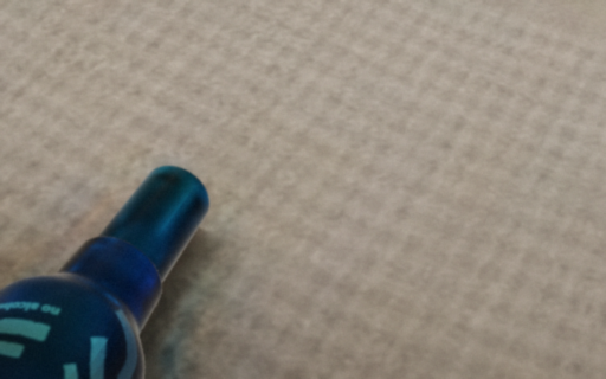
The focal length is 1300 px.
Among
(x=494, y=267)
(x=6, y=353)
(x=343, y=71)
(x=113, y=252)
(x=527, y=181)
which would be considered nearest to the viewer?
(x=6, y=353)

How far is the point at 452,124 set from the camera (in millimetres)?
401

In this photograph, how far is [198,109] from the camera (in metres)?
0.401

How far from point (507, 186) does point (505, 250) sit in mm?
27

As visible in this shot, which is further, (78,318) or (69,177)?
(69,177)

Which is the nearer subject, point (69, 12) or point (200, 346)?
point (200, 346)

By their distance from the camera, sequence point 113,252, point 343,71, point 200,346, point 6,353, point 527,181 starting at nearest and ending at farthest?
point 6,353, point 113,252, point 200,346, point 527,181, point 343,71

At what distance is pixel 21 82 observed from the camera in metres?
0.407

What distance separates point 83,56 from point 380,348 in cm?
15.1

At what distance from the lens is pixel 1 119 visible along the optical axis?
393 millimetres

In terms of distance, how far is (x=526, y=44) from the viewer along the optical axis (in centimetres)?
43.5

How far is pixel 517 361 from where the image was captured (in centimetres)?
33.0

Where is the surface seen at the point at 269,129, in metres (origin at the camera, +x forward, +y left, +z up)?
(0.395, 0.010, 0.018)

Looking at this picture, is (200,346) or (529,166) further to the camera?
(529,166)

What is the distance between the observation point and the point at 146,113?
399 mm

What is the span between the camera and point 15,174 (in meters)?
0.375

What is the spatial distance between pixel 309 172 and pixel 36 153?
0.080 m

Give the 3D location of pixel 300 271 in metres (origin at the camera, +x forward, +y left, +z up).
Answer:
(0.350, 0.001, -0.022)

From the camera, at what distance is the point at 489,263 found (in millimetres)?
356

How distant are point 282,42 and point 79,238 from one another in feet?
0.362

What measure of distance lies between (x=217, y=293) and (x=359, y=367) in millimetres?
44

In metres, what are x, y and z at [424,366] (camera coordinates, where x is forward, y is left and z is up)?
(0.327, -0.030, -0.044)

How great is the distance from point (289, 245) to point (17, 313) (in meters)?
0.097
